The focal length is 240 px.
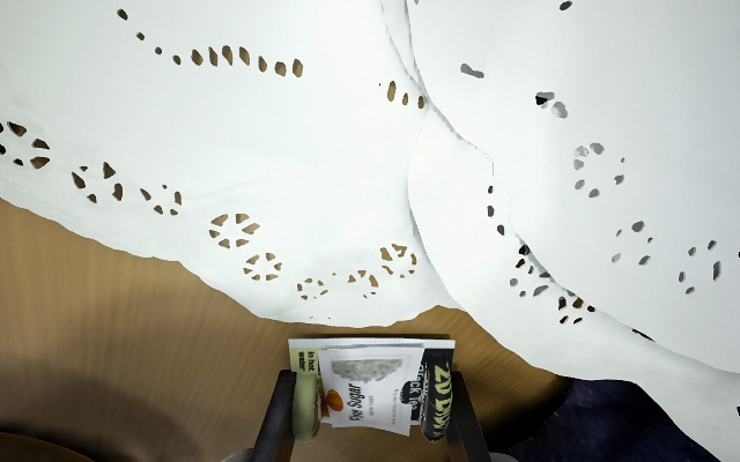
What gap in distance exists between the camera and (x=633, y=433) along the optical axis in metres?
0.082

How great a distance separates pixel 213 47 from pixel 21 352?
0.500ft

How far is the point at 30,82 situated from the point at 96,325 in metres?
0.085

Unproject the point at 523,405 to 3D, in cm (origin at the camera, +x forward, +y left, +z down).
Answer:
(11.8, -7.7, 8.8)

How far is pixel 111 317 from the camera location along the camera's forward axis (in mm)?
90

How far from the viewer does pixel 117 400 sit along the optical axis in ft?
0.378

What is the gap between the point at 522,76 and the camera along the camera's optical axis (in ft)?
0.157

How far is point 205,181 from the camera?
0.210 feet

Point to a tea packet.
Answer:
(434, 411)

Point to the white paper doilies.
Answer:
(304,144)

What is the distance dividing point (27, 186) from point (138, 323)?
56 mm

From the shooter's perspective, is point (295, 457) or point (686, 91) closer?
point (686, 91)

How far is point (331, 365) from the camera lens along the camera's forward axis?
0.305ft

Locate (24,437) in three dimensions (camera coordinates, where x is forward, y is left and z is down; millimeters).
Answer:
(130, 190, 114)

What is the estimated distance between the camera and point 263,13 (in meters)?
0.048

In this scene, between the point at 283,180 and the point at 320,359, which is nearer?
the point at 283,180

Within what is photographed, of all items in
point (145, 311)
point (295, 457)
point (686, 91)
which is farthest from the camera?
point (295, 457)

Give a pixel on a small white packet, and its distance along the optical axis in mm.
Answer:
[350,372], 94 mm

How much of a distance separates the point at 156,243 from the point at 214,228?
0.020 meters

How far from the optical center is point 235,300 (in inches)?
3.38
